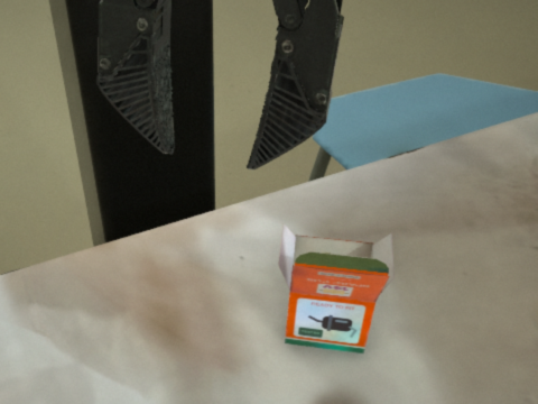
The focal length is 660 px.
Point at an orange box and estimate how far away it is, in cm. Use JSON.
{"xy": [339, 321], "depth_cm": 38.9}
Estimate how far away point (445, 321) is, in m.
0.420
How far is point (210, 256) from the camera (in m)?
0.472
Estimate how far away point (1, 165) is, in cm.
200.6
